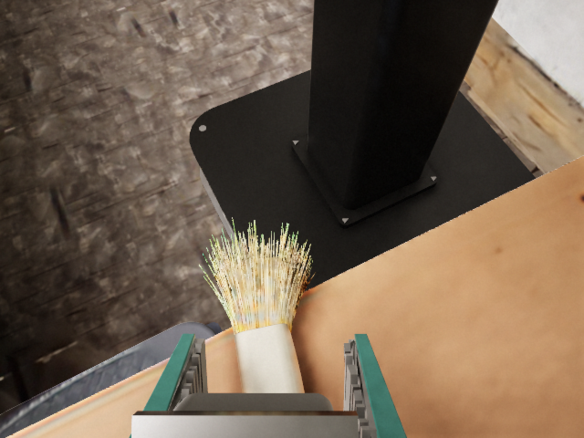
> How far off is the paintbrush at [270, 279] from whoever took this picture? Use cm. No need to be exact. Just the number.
18
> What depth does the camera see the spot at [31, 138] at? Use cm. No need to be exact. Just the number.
126
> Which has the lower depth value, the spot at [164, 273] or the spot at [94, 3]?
spot at [164, 273]
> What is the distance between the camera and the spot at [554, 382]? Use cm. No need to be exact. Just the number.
18
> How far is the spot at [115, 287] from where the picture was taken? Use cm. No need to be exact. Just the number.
108
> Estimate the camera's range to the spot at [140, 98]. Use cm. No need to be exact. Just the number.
133
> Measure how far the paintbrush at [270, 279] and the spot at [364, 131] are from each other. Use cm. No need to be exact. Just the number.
41
